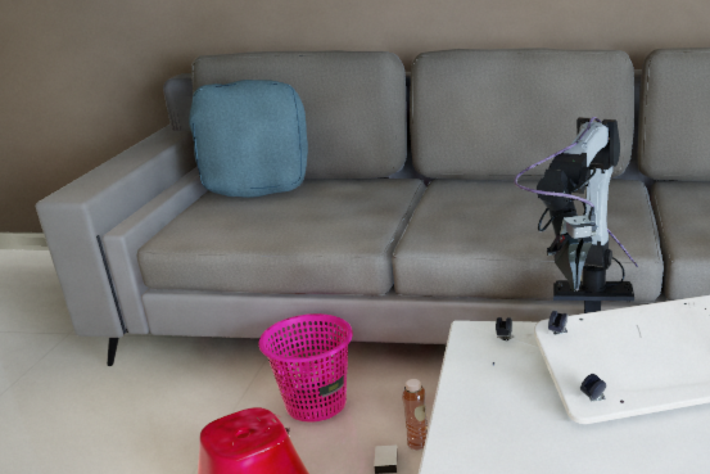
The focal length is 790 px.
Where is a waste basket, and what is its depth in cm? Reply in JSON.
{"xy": [329, 397], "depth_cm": 240.9}
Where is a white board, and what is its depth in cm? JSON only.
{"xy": [650, 337], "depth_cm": 176.6}
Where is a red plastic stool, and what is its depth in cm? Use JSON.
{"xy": [257, 447], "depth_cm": 192.5}
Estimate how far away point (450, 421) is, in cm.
163.6
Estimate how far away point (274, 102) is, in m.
2.74
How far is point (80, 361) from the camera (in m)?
2.74
